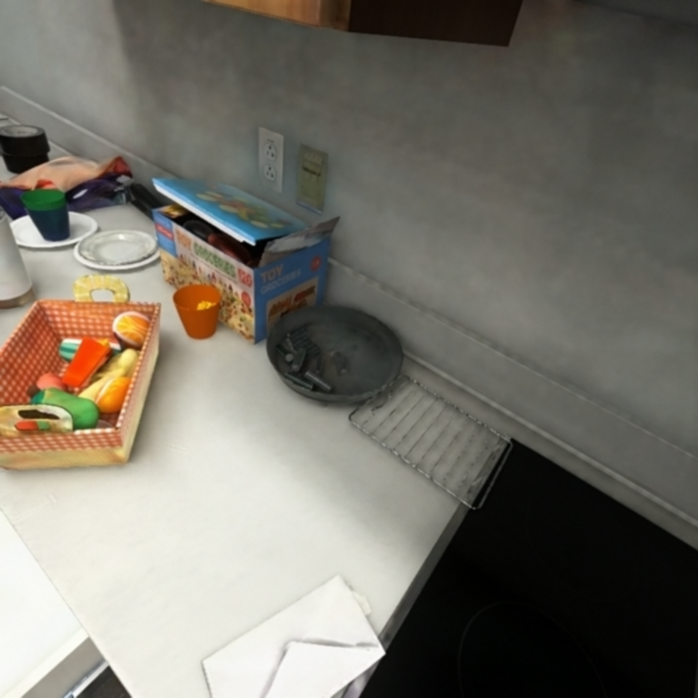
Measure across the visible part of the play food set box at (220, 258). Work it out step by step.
Physical size: about 33.6 cm
Edge pixels: (158, 241), (324, 288)
Size in the image = sqrt((324 - 158)^2 + (288 - 241)^2) = 173 px
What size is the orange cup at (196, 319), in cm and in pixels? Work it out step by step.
Physical size: about 9.9 cm
Edge pixels: (196, 284), (196, 339)
Size in the image = 339 - 284 = 55 px
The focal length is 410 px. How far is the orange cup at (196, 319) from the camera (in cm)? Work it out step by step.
Depth = focal length * physical size / size in the image = 410 * 9.9 / 55 = 73.8 cm
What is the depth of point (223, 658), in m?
0.411
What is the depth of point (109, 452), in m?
0.517
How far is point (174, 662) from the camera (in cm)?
40.6
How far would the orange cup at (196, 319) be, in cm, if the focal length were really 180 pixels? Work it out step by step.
Depth = focal length * physical size / size in the image = 180 * 9.9 / 55 = 32.4 cm
